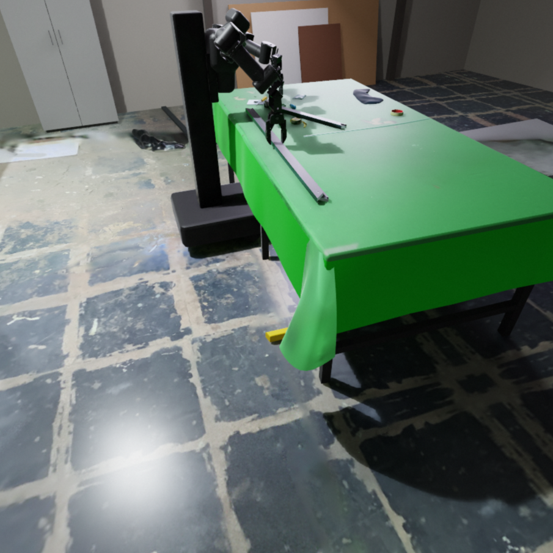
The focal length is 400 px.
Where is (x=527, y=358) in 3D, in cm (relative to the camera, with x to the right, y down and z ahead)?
(129.2, 42.5, 209.2)

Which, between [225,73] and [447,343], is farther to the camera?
[225,73]

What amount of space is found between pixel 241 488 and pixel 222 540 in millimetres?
188

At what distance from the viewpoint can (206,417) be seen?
1.844m

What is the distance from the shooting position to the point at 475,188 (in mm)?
1778

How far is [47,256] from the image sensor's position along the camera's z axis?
2.871m

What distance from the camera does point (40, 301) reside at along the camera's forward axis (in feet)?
8.153

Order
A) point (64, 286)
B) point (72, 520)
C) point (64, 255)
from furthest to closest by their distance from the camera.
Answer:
point (64, 255)
point (64, 286)
point (72, 520)

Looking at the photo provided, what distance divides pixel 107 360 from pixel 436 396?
5.449 feet

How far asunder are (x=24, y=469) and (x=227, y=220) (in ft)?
5.789

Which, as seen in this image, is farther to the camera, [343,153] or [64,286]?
[64,286]

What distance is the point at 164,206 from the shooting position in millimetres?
3434

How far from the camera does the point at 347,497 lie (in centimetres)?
156.6

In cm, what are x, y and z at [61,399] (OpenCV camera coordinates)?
(-103.1, 59.1, 192.2)

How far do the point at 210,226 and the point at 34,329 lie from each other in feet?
4.008

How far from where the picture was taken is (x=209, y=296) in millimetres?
2505

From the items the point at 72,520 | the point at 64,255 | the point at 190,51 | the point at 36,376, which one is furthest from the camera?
the point at 64,255

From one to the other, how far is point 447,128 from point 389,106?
545mm

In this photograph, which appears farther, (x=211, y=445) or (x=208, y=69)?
(x=208, y=69)

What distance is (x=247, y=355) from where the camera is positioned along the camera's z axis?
2129 mm

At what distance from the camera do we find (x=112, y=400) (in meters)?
1.917

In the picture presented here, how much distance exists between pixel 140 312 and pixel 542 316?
7.695ft

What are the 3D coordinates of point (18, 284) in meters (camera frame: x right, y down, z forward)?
(-1.690, 0.052, 2.621)
